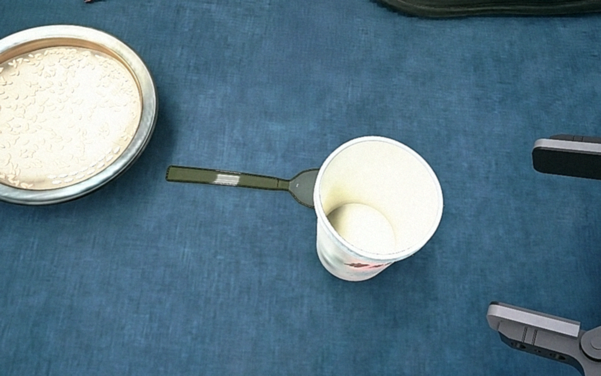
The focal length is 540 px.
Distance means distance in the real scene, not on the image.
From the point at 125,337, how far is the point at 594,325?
0.310 metres

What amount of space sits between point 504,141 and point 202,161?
230 mm

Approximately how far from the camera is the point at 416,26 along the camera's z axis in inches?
17.91

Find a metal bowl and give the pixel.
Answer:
[86, 36]

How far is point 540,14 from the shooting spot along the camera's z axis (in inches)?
18.28

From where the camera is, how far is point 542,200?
0.402 meters

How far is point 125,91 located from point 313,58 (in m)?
0.148

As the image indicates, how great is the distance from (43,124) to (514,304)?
1.121 feet

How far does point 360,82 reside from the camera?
1.406 feet

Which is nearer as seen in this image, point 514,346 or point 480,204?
point 514,346

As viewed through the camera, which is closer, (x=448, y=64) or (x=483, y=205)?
(x=483, y=205)

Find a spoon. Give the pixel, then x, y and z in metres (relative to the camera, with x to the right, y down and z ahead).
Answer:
[306, 177], at (0.004, -0.007, 0.389)

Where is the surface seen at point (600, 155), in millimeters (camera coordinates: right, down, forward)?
(146, -16, 264)

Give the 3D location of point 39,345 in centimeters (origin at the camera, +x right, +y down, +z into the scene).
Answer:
(-16.1, 9.7, 33.4)

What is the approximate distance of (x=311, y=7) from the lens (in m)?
0.454

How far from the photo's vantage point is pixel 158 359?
337mm

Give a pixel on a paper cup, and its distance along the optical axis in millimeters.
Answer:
[388,177], 338 millimeters

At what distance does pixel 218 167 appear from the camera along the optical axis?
1.280ft

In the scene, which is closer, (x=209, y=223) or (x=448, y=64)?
(x=209, y=223)

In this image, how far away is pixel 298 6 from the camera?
45.3 cm
